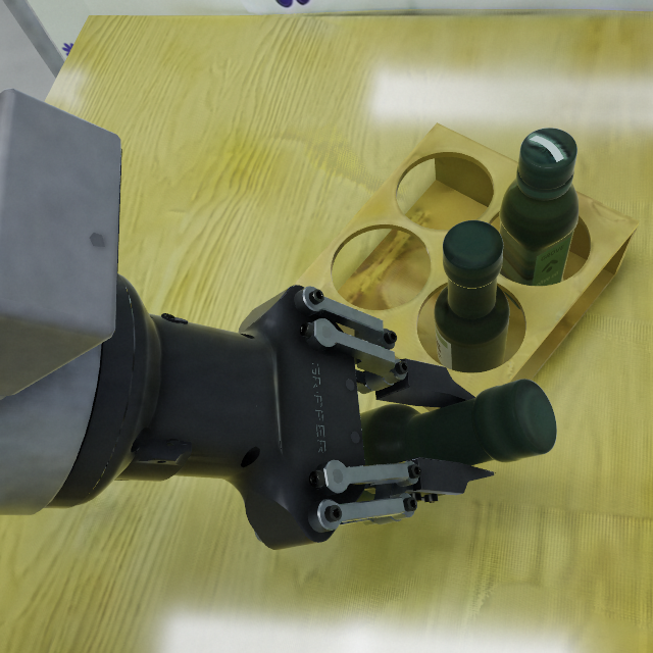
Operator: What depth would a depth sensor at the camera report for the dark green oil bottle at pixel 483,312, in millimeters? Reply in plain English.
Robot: About 407 mm.
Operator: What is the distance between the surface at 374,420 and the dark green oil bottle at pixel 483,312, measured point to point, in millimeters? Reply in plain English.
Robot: It comes to 120 mm.
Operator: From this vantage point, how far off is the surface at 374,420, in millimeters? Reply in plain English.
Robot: The depth is 325 mm.
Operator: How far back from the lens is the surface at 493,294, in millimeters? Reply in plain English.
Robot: 398 mm, roughly.
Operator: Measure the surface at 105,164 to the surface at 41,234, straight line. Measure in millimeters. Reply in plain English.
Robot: My estimate is 21 mm.
